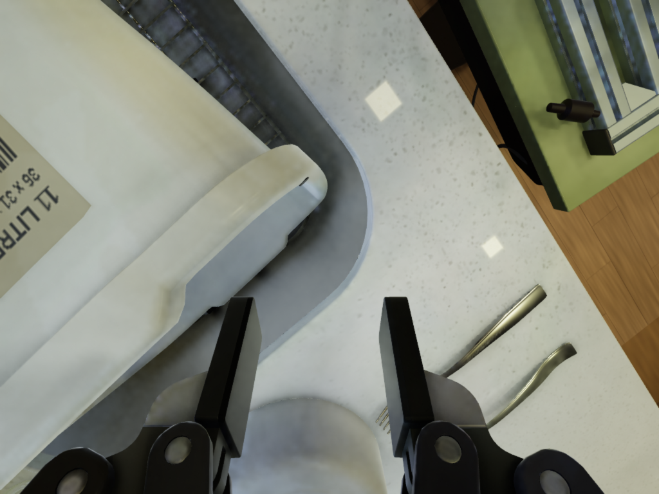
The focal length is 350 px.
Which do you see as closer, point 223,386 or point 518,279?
point 223,386

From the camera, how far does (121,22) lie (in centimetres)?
18.7

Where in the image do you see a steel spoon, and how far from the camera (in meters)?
[565, 353], 0.363 meters

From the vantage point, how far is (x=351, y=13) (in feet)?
0.85

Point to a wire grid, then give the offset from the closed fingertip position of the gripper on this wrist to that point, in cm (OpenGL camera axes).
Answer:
(284, 139), offset (-5.8, 16.7, -36.6)

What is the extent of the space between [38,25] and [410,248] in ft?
0.90

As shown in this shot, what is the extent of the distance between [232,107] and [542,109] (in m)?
0.42

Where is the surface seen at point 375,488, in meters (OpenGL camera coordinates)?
(0.038, -0.202, -0.294)

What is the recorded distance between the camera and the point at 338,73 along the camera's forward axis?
0.27m

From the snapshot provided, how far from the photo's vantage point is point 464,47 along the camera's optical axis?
51.4 cm

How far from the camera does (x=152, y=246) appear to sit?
137 millimetres

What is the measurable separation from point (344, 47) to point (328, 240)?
0.742ft

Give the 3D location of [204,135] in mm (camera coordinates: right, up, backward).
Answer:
(-59, 53, -167)

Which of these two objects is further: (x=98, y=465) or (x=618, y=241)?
(x=618, y=241)

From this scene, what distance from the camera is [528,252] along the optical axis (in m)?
0.33

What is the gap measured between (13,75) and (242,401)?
18.6 centimetres

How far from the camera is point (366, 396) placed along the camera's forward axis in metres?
0.34

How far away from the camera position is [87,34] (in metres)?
0.17

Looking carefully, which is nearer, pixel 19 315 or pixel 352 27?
pixel 19 315

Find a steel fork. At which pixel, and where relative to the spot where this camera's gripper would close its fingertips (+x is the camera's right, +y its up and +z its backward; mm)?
[528,304], offset (195, -34, -226)
